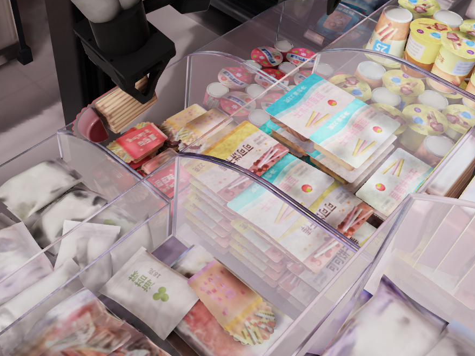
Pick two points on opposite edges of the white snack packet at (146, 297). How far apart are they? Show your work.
Actual size ≈ 6.9 cm
Opposite edges: (134, 314), (169, 267)
Size in the image = √((169 − 134)² + (314 − 267)²) = 59 px
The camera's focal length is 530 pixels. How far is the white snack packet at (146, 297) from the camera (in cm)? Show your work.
Depth = focal length × actual size / size in the image = 530 × 6.9 / 59 = 62.0 cm
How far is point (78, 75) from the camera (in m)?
1.190
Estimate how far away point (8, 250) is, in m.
0.691
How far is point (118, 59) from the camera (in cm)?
54.4
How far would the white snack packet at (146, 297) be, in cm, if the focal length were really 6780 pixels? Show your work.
Depth = focal length × actual size / size in the image = 6780 × 6.9 / 59 = 792.9 cm
